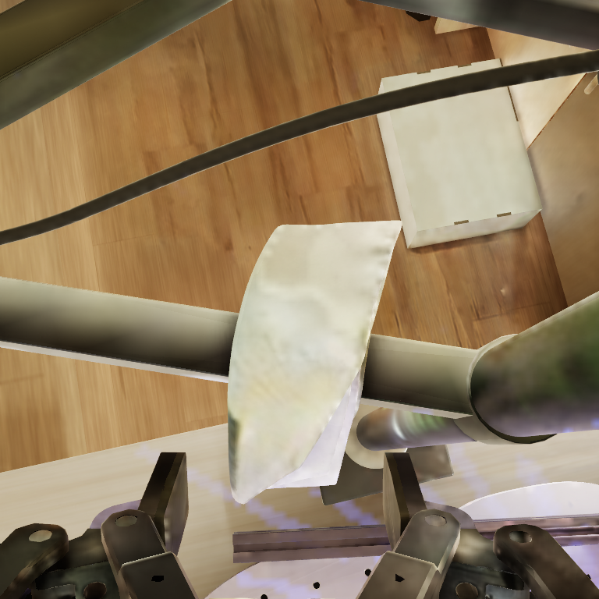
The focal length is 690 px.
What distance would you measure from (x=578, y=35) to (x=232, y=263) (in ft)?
4.960

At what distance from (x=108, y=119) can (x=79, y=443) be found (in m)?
0.808

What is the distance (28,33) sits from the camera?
0.202 meters

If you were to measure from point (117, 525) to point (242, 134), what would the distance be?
1.667 metres

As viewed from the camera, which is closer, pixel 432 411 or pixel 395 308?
pixel 432 411

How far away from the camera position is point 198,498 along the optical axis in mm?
532

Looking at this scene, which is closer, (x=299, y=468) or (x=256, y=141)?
(x=256, y=141)

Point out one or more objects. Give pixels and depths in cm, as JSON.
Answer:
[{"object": "cloth", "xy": [293, 315], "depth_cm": 20.1}]

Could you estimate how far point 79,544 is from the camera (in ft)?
0.547

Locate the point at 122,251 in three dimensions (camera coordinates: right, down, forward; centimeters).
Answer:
(-43.3, -11.7, 169.0)

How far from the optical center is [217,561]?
1.713ft

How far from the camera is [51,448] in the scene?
1.588 meters

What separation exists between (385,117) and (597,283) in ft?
2.061

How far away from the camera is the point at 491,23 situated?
0.198 meters

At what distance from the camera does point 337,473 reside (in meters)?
0.223

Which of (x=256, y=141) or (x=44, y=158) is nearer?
(x=256, y=141)

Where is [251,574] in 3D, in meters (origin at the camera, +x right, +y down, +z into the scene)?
(-0.035, 0.203, 0.511)

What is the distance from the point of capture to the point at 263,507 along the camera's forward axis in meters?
0.531
